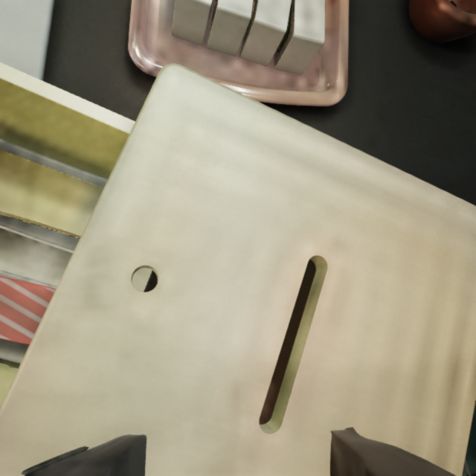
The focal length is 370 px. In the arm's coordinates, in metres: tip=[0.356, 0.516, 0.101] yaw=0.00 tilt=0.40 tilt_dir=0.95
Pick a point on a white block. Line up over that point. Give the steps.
White block: pixel (233, 22)
Going straight down, the gripper lands at: (204, 391)
Error right in the image ≈ 0.026 m
Error up in the image ≈ 0.191 m
Image right, in the arm's axes = (cos(yaw), sin(yaw)) = (cos(0.00), sin(0.00)) = (1.000, 0.000)
Image up, in the arm's axes = (-sin(yaw), cos(yaw)) = (0.000, 1.000)
Move = error right × image right + error up × image up = 0.026 × (1.000, 0.000) + 0.191 × (0.000, 1.000) = (0.026, 0.191) m
New position = tip + move = (0.356, 0.516) + (0.026, 0.191) = (0.382, 0.707) m
Length of the move = √(0.026² + 0.191²) = 0.193 m
Lined up to begin with (within 0.02 m)? 0.193 ≥ 0.02, so no
